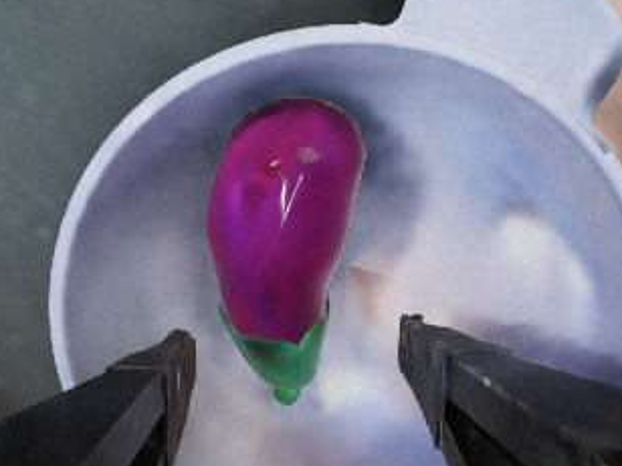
- Quick one: depth of the purple toy eggplant at (x=277, y=297) (cm)?
- Depth: 14.1cm.
- What distance separates the point at (x=154, y=126) from the camera (cm)?
- 12.0cm.
- depth of the point at (x=176, y=156)
In cm, please.
- Its depth is about 14.5cm.
- How far off is the point at (x=592, y=81) from whoever took this picture (cm)?
- 10.8cm from the camera.
- Let me know the depth of the point at (x=146, y=313). In cm, please.
- Roughly 15.8cm.
- How much distance separates the camera from the point at (x=3, y=61) (cm)?
- Around 16.8cm.
- In the actual world, the point at (x=146, y=313) is how far from the purple toy eggplant at (x=277, y=297) (cm)?
- It's about 3.9cm.
